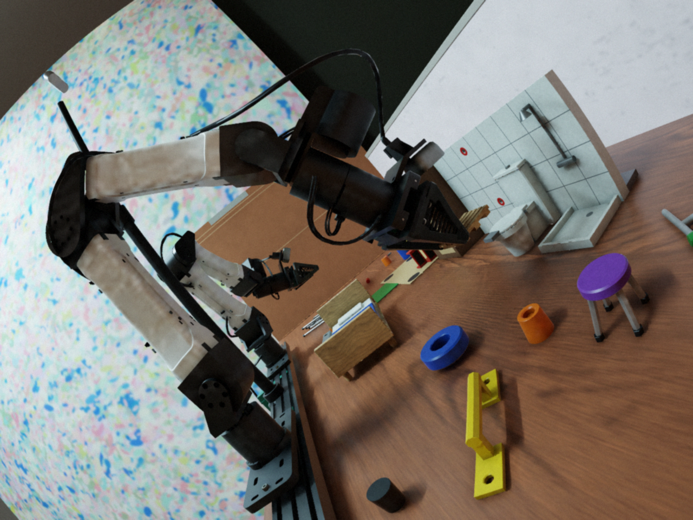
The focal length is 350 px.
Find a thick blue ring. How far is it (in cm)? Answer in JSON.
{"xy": [441, 357], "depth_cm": 35.9}
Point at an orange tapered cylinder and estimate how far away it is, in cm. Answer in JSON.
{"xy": [535, 332], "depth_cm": 28.4}
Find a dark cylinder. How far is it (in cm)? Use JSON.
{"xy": [384, 492], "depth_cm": 22.4}
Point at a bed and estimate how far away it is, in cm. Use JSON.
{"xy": [343, 351], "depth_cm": 52.6}
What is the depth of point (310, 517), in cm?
24.4
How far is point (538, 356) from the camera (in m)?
0.272
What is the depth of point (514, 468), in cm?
19.0
